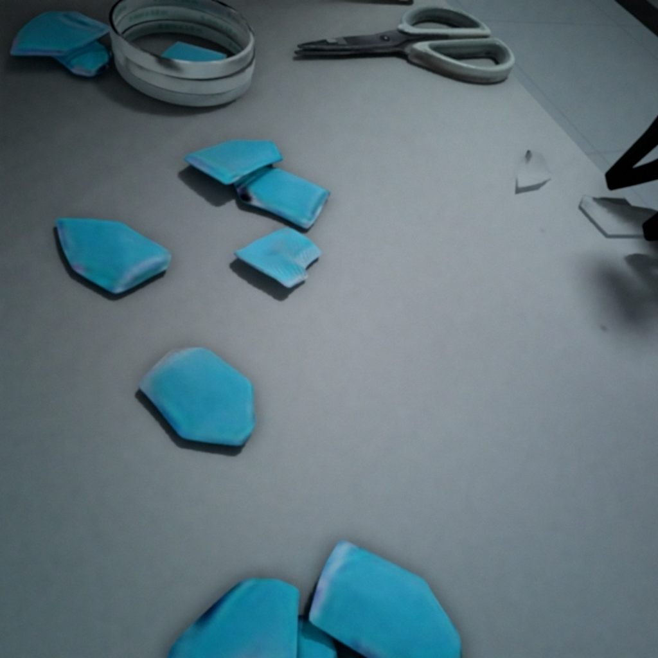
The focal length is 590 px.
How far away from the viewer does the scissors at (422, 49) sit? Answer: 42.8 centimeters
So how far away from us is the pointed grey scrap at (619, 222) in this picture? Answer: 36.9 centimeters
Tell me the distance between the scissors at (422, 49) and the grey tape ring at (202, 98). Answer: 18.0 centimeters
